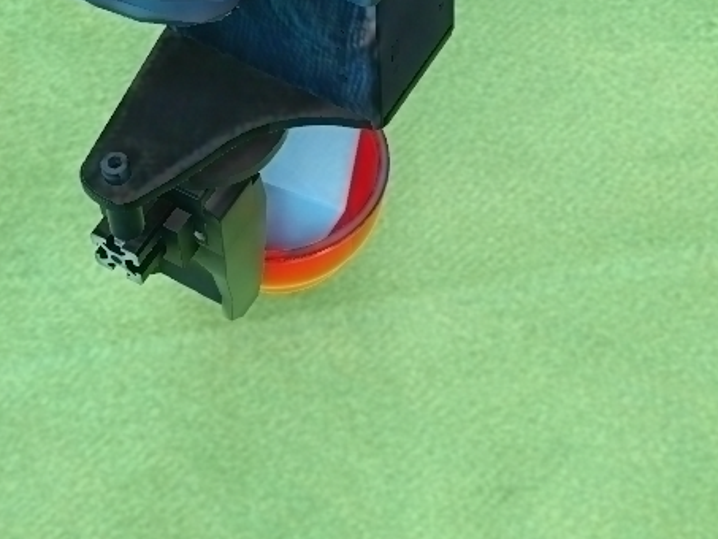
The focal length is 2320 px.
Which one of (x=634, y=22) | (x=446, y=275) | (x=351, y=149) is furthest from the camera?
(x=634, y=22)

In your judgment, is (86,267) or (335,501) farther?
(86,267)

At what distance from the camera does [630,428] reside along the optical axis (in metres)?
0.480

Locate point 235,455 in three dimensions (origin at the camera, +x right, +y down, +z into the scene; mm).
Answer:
(-26, 39, 481)

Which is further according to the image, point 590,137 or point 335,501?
point 590,137

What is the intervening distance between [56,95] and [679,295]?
5.94 inches

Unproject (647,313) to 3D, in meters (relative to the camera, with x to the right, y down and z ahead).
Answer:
(0.062, 0.009, 0.496)

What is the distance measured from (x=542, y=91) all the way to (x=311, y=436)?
10.3cm

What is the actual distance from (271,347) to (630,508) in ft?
0.275

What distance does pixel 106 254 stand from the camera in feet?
1.384

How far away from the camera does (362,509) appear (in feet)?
1.551

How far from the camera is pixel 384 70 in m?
0.395

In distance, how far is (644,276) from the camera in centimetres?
50.1

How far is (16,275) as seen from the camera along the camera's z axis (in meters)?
0.508

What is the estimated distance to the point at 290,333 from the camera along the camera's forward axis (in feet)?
1.629

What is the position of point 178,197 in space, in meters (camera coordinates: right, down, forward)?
(-0.032, -0.013, 0.415)

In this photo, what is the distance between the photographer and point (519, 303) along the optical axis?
19.63 inches

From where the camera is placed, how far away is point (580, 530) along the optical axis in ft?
1.535

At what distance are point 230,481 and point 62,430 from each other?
0.038 metres

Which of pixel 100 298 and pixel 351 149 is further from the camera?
pixel 100 298

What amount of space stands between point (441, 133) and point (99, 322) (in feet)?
0.293

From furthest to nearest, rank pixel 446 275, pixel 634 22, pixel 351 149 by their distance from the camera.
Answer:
pixel 634 22 → pixel 446 275 → pixel 351 149

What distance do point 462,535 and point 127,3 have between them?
5.71 inches
